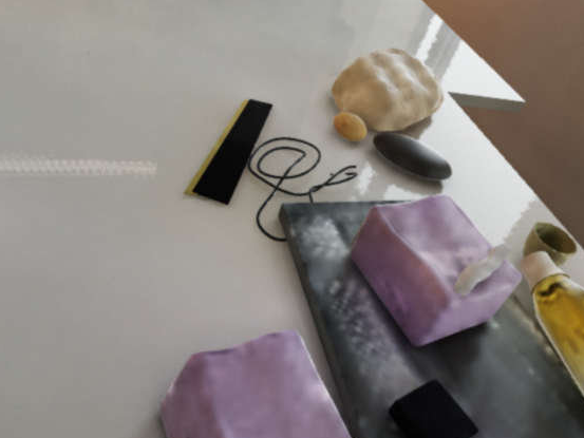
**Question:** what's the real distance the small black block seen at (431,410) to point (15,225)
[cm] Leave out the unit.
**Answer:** 36.6

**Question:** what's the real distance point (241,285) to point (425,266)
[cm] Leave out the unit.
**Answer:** 16.2

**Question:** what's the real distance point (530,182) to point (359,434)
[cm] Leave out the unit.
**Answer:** 186.9

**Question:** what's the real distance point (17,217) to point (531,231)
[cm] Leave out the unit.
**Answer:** 52.3

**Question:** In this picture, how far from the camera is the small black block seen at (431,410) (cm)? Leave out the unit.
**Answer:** 39.6

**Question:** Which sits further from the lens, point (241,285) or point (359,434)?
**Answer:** point (241,285)

